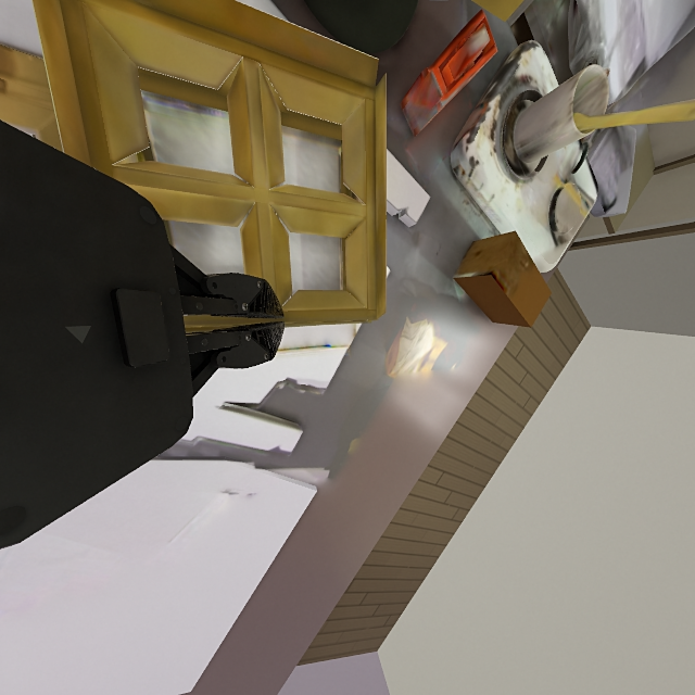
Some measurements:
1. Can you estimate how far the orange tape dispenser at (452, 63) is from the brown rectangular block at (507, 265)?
~28.6 cm
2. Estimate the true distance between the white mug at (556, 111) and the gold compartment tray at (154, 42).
~48.2 cm
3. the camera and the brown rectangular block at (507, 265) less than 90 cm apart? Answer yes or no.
Yes
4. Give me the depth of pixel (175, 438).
~7.0 cm
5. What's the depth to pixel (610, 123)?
~29.3 cm
